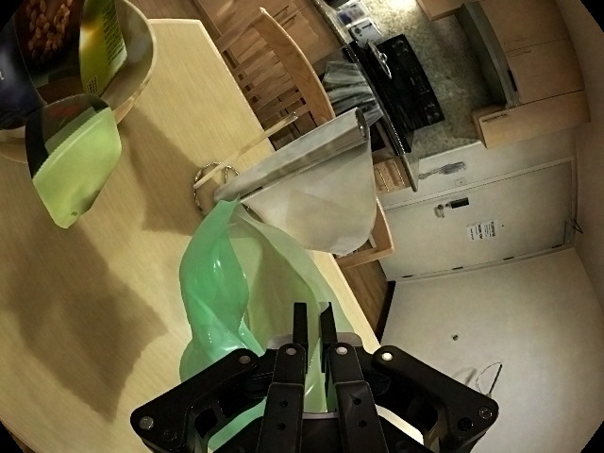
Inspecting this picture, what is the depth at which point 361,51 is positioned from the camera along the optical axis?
1135 millimetres

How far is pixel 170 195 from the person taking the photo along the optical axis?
35.2 centimetres

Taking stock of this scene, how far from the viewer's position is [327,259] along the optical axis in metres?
0.65

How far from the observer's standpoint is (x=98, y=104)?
11.4cm

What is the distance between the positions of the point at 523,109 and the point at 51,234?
2.20 metres

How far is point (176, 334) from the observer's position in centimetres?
31.0

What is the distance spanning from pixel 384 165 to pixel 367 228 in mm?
1441

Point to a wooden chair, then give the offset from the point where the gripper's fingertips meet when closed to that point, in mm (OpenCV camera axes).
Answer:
[323,106], offset (54, -395, 504)

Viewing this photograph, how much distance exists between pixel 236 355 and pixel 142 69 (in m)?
0.36

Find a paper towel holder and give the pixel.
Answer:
(237, 155)

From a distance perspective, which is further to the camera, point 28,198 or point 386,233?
point 386,233

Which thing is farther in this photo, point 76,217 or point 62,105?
point 76,217

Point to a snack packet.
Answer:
(74, 133)

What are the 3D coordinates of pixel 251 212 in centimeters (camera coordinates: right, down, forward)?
(-10.0, -2.7, 48.1)

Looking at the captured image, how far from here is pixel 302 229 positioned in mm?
399

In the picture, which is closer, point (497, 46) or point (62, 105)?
point (62, 105)

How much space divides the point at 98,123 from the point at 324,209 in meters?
0.30

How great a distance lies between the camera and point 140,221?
0.30 meters

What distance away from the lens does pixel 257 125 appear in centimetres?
54.4

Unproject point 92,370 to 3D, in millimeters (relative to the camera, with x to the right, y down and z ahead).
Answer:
(-269, 185, 196)
